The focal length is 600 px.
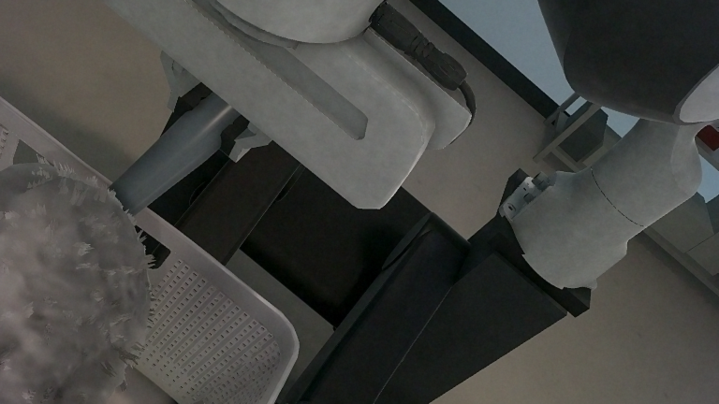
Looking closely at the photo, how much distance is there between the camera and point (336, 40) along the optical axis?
236 mm

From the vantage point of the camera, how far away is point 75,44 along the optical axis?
1.63 metres

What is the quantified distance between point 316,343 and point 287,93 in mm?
1259

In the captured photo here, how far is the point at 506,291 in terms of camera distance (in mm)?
872

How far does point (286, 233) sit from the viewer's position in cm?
98.9

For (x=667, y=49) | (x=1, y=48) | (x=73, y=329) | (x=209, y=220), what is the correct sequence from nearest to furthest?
(x=667, y=49)
(x=73, y=329)
(x=209, y=220)
(x=1, y=48)

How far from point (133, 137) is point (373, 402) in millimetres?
1092

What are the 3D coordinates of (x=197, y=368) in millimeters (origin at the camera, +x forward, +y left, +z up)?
(371, 101, -104)

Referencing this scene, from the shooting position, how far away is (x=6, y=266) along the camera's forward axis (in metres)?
0.22

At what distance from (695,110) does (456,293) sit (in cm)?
74.9

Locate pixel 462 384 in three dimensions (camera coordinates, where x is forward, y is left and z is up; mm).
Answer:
(1654, -286, -506)

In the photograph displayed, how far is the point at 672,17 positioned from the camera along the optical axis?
0.15 m

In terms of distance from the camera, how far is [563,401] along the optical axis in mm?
1850

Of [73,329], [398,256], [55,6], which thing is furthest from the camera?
[55,6]

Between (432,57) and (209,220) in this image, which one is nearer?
(432,57)

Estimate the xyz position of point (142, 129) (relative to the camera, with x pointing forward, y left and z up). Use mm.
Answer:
(1574, 571, 191)

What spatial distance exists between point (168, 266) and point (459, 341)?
696mm

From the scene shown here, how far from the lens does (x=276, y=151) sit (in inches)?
35.66

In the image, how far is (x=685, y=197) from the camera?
74.3 cm

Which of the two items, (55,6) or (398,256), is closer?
(398,256)

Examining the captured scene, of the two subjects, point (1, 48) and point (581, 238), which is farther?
point (1, 48)

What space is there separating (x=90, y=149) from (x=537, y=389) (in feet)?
4.70

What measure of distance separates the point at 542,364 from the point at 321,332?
0.82 metres
